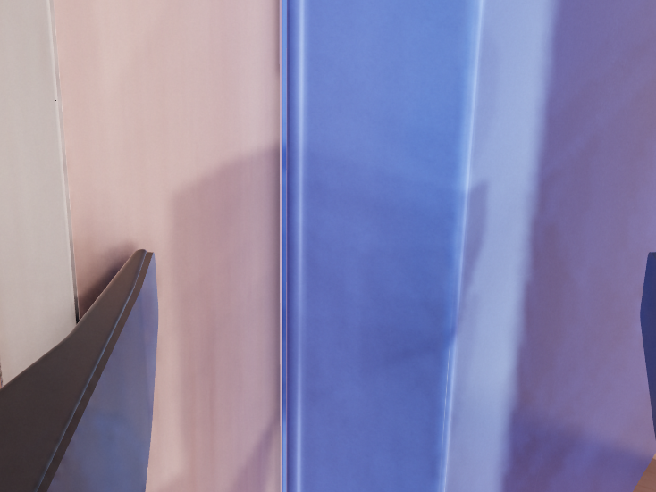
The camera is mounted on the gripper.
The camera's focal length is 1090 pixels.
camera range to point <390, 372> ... 8 in
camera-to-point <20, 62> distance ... 6 in
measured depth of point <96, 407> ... 5 in
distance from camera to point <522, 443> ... 10 in
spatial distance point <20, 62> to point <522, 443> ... 6 in
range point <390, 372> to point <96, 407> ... 3 in
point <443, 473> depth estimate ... 8 in
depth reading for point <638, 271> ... 12 in
